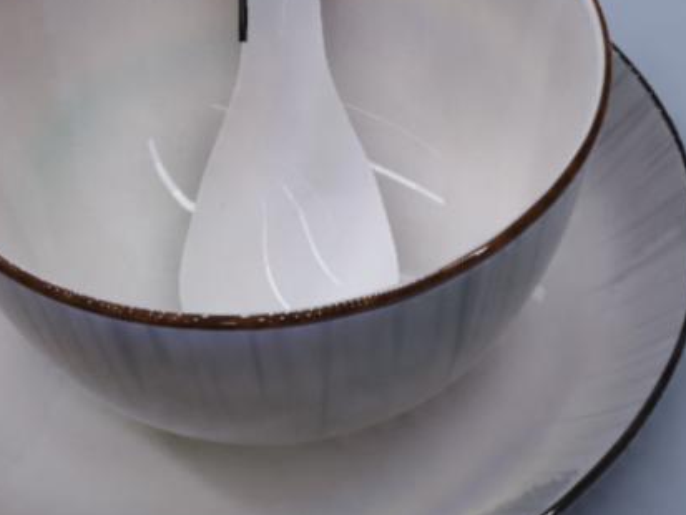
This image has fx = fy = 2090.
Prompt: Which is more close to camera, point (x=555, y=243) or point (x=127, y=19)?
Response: Point (x=555, y=243).

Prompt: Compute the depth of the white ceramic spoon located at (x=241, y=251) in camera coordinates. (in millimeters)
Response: 383mm.

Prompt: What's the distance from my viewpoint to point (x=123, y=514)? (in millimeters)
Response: 366mm.

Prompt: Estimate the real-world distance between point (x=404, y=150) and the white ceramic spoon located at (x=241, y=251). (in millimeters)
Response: 40mm.

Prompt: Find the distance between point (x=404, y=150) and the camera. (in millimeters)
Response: 399mm.

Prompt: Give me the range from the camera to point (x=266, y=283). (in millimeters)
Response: 383mm.

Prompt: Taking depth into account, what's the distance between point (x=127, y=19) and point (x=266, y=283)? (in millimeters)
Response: 57mm.

